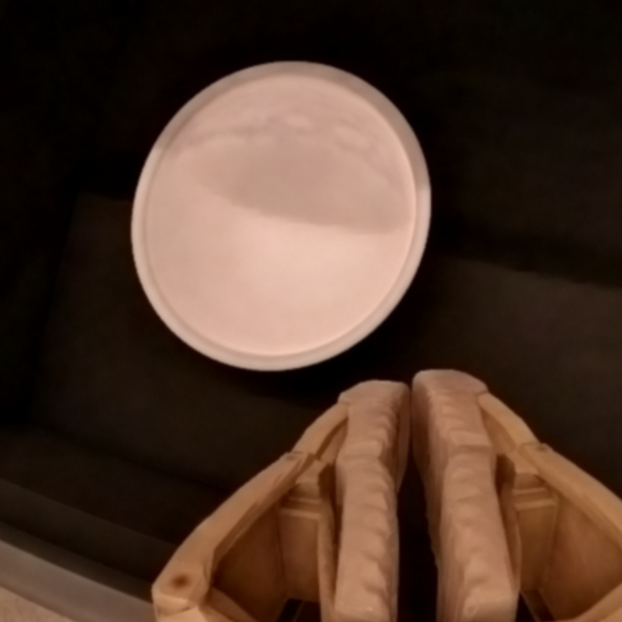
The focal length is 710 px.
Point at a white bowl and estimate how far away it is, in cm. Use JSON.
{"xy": [248, 247], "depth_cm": 33.5}
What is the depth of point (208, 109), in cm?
29.4
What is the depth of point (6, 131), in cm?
29.7
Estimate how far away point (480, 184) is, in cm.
33.8
